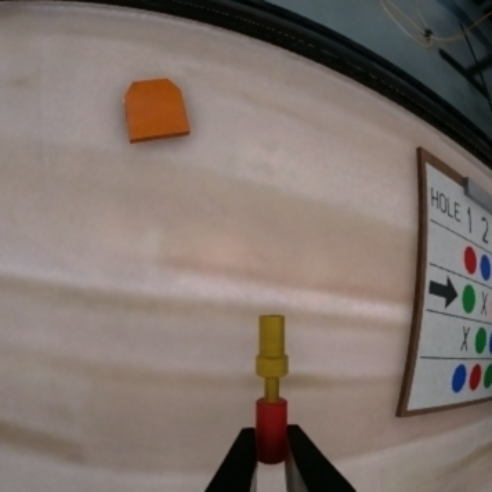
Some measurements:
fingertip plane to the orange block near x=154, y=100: 7.1 cm.
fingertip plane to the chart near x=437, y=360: 8.3 cm.
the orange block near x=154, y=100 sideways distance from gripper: Left by 5.1 cm.
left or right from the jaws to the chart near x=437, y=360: Right.
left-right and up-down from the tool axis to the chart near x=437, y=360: Right by 11.8 cm, down by 2.9 cm.
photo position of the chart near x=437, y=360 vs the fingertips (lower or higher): Higher.
